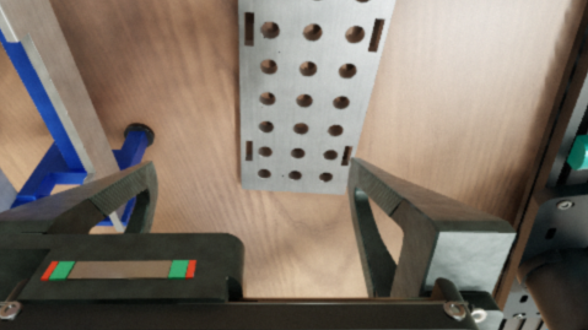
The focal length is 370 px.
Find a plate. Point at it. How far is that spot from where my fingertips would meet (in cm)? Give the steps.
Where the fingertips would meet: pixel (252, 179), depth ≈ 17.6 cm
Plate: pixel (362, 11), depth ≈ 20.3 cm
Forward = object depth − fingertip depth = 20.3 − 17.6 = 2.7 cm
Right of the fingertips ≈ 5.8 cm
Down from the fingertips ≈ -8.7 cm
Total distance = √(forward² + right² + down²) = √(2.7² + 5.8² + (-8.7)²) = 10.8 cm
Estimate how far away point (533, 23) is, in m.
0.212
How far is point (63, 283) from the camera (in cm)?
8.1
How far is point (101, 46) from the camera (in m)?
0.233
